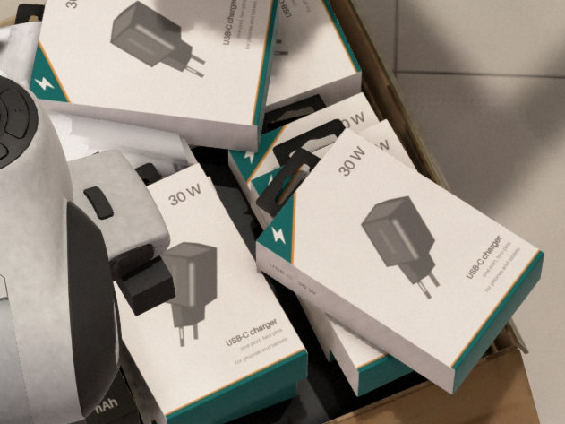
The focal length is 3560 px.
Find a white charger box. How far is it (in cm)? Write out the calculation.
Location: (386, 236)
Edge pixels: (274, 177), (503, 327)
Size in pixels = √((503 − 274)² + (327 − 177)²) = 274 px
Physical size ≈ 17.3 cm
Depth = focal length × physical size / size in pixels = 3560 × 17.3 / 274 = 224.8 cm
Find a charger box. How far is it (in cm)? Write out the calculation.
Location: (209, 69)
Edge pixels: (37, 45), (271, 74)
Size in pixels = √((271 − 37)² + (74 − 45)²) = 236 px
Physical size ≈ 15.2 cm
Depth = focal length × physical size / size in pixels = 3560 × 15.2 / 236 = 229.3 cm
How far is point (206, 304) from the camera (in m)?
2.210
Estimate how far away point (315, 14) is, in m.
2.348
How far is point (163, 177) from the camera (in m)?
2.273
